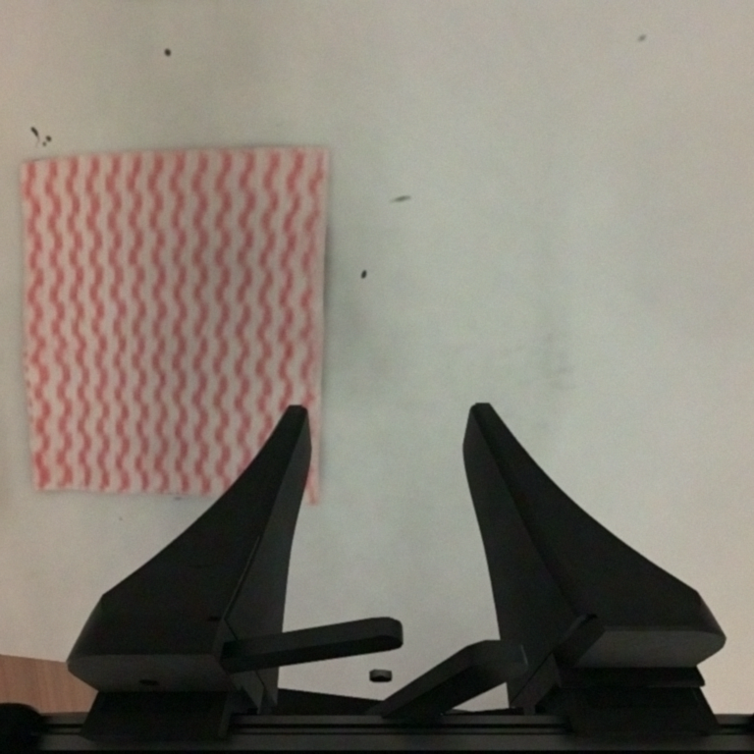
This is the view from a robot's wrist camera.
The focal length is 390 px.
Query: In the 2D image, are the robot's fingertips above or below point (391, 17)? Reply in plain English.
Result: The robot's fingertips appear below point (391, 17) in the 2D image.
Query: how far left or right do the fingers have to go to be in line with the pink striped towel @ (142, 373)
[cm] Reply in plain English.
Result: The TCP must translate sideways to align with the pink striped towel @ (142, 373), by 16.6 cm left.
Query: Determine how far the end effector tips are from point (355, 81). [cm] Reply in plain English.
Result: Measured from the fingertips, point (355, 81) is 22.5 cm away.
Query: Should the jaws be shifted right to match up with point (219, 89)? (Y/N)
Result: N.
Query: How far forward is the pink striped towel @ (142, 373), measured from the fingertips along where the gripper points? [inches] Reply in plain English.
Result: The pink striped towel @ (142, 373) lies ahead of the gripper tips, along the gripper axis, by 4.9 in.
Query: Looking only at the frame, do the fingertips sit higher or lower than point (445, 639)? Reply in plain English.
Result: The fingertips are higher in the frame.
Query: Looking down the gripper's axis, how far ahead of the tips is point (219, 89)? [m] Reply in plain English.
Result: The fingertips would draw level with point (219, 89) after a forward move of 0.221 m.
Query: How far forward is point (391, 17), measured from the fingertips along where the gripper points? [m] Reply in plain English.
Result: The gripper's remaining advance to be level with point (391, 17) is 0.225 m.
